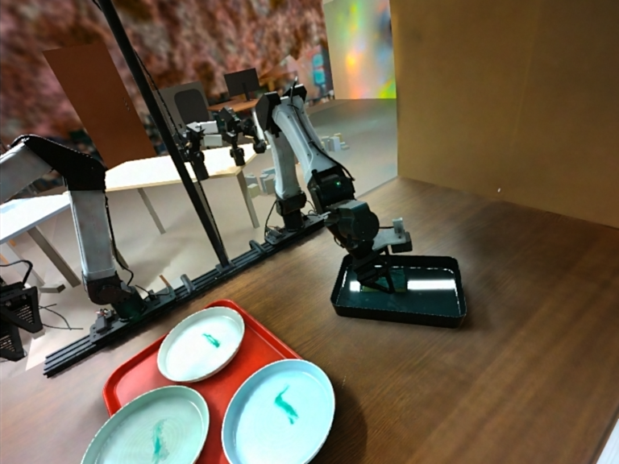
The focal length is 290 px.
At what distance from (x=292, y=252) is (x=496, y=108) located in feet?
2.365

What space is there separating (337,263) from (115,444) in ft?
1.876

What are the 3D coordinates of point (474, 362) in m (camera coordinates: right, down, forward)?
(0.285, 0.225, 0.499)

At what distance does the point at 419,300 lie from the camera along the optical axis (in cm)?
62.1

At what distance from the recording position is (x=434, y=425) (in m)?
0.430

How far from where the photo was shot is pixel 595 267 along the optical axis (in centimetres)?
62.3

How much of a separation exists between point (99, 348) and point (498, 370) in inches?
32.98

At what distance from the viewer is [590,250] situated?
0.666 metres

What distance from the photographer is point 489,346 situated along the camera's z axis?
0.517 m

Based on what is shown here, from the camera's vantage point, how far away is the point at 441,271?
0.680 meters

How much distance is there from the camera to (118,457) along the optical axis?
0.453 m

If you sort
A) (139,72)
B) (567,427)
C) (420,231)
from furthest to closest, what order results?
(420,231) > (139,72) > (567,427)

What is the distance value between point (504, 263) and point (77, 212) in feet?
3.085

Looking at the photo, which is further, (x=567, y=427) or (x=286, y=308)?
(x=286, y=308)

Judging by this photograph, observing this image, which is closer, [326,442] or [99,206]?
[326,442]

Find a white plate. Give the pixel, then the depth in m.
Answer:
(213, 349), 0.617 m

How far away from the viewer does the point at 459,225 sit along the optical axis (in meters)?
0.844

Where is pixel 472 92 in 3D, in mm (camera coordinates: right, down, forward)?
(485, -415, 858)
